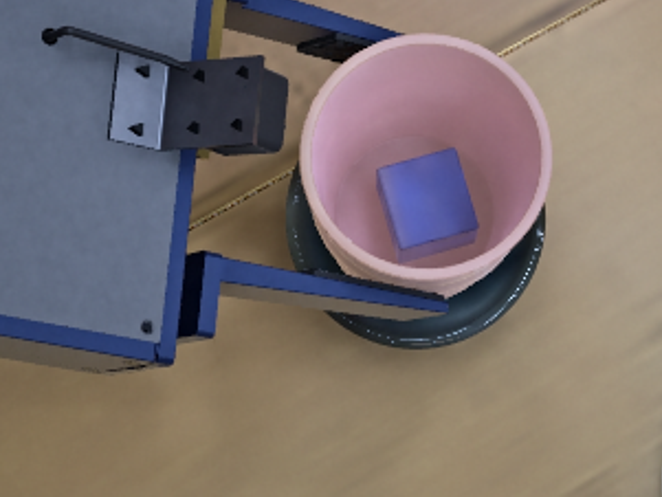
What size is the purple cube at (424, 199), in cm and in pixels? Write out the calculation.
True span ≈ 3.5 cm
Edges: (413, 158), (440, 252)
Span in pixels = √((440 - 413)² + (252 - 158)²) = 98 px
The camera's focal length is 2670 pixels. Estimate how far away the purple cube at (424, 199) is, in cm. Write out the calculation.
Depth = focal length × true span / span in pixels = 2670 × 3.5 / 98 = 95.4 cm
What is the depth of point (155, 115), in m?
0.804
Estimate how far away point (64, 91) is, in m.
0.791
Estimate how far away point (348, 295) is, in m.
0.844
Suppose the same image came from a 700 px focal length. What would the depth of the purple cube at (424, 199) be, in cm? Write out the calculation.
Depth = focal length × true span / span in pixels = 700 × 3.5 / 98 = 25.0 cm
